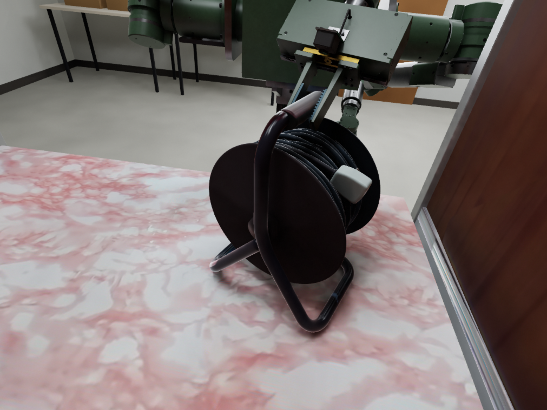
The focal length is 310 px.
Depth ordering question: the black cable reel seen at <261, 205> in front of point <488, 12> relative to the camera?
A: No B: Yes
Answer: B
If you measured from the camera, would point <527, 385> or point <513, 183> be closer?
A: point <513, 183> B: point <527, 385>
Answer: B
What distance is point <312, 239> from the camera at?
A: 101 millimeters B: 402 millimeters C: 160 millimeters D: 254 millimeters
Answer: B
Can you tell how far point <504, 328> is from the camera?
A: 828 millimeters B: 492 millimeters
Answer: B
